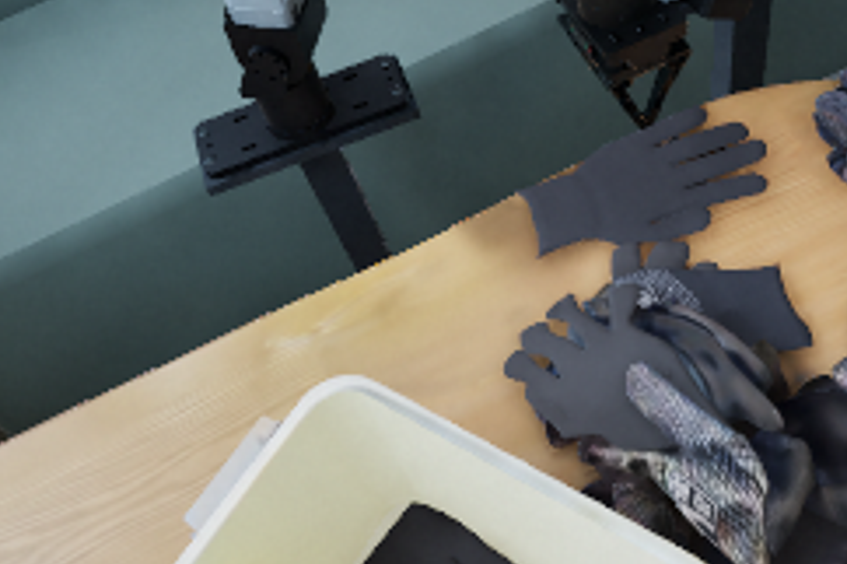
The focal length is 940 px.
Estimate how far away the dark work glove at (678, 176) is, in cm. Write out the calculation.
Real span ≈ 20.6 cm
Edges: (539, 238), (761, 140)
Apparent span = √((761 - 539)² + (238 - 140)²) = 243 px
Distance from the camera = focal length · real span / apparent span = 940 · 20.6 / 243 = 79.7 cm
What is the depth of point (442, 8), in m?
1.204
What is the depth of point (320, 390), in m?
0.567
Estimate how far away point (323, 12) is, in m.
0.804
